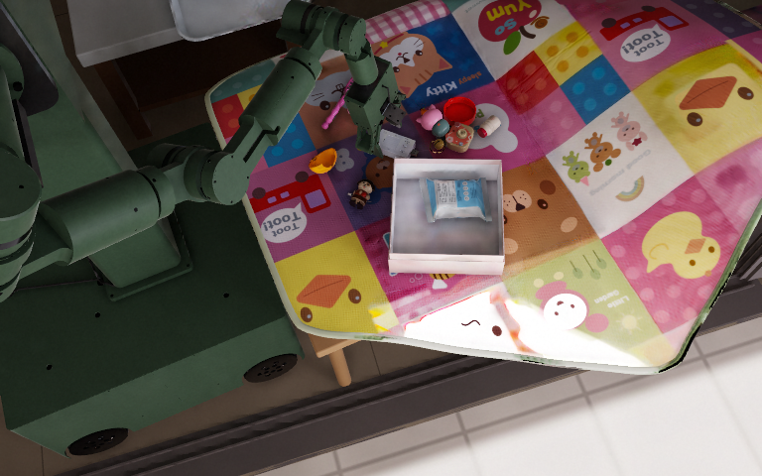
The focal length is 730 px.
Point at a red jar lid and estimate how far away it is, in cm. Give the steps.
Location: (451, 109)
Edges: (443, 111), (476, 111)
Size in pixels = 476 - 443 = 33 px
Physical size ~ 6.4 cm
Distance from the camera = focal length * physical size / size in pixels = 730 * 6.4 / 33 = 141.6 cm
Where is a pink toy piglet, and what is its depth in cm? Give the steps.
Location: (435, 120)
Edges: (420, 109), (447, 132)
Size in pixels = sqrt((447 - 420)**2 + (132 - 109)**2) = 35 px
Physical size ~ 7.2 cm
Distance from the camera = focal length * physical size / size in pixels = 730 * 7.2 / 35 = 150.2 cm
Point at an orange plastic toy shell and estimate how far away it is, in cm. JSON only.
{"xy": [323, 160], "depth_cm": 141.9}
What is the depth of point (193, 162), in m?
0.95
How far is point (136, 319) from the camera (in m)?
1.48
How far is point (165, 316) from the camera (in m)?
1.48
